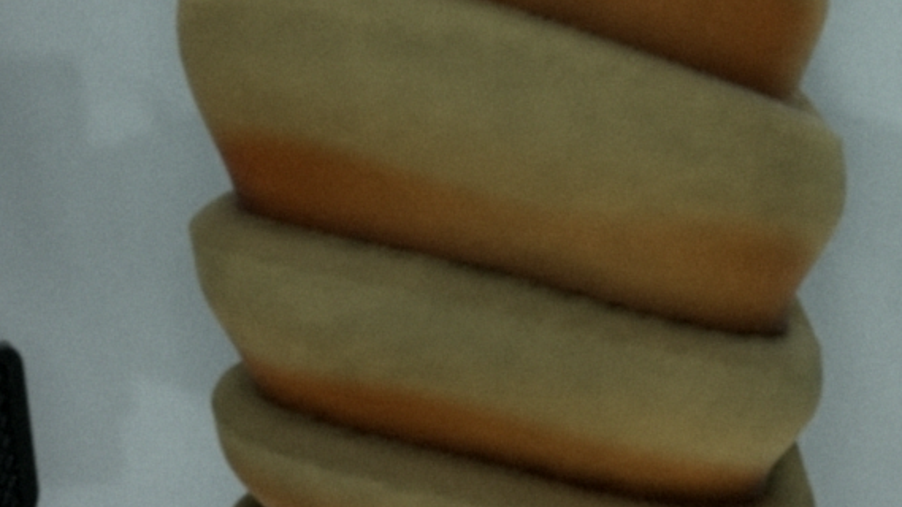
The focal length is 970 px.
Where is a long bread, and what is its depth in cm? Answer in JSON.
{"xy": [523, 189], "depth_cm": 7.7}
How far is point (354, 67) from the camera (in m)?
0.07
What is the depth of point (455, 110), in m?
0.07
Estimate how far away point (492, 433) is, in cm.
8.4
